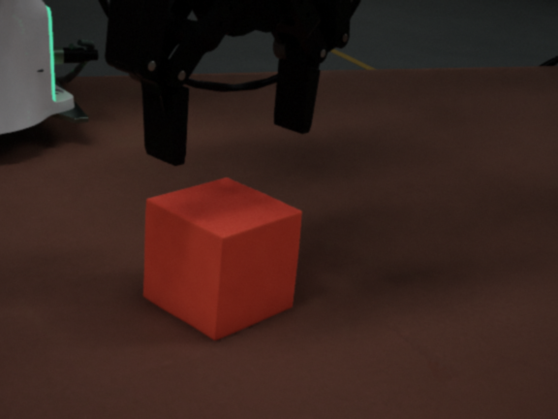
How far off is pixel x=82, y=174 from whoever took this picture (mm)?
Looks like 655 millimeters.
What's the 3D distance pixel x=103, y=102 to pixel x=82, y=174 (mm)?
That's roughly 196 millimeters.
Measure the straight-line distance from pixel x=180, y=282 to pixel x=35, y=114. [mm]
Close to 272 millimeters.
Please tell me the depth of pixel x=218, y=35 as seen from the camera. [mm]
About 400 millimeters from the camera.
